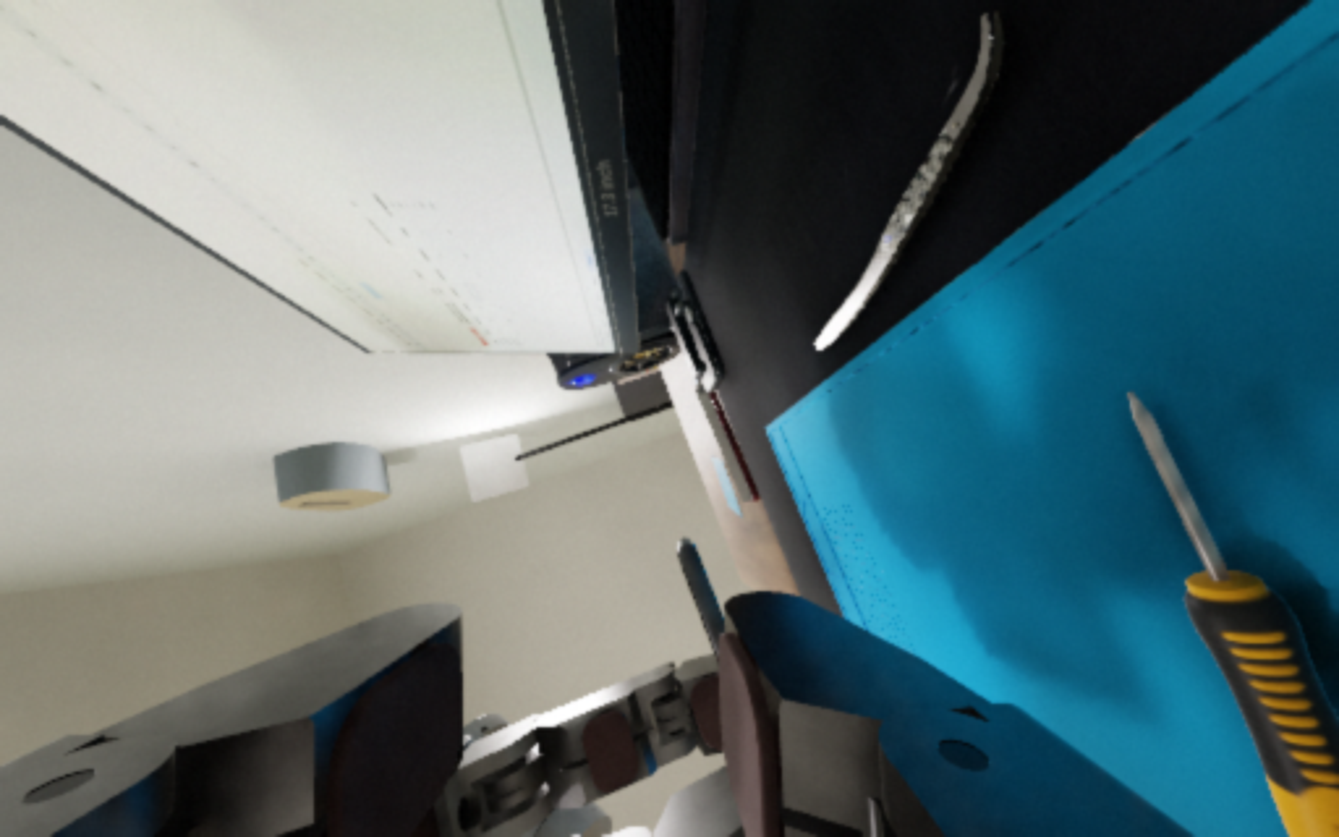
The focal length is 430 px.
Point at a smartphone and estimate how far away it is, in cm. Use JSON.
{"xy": [744, 477], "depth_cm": 48.6}
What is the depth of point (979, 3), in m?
0.10
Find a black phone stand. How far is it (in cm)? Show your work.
Location: (694, 351)
Endpoints: (674, 287), (715, 389)
Size in pixels = √((715 - 674)² + (389 - 287)²) = 110 px
True size ≈ 11.5 cm
Distance = focal length · true size / size in pixels = 430 · 11.5 / 110 = 45.0 cm
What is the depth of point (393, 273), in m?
0.27
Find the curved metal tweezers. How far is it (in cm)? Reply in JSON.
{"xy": [900, 236], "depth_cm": 13.9}
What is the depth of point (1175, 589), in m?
0.10
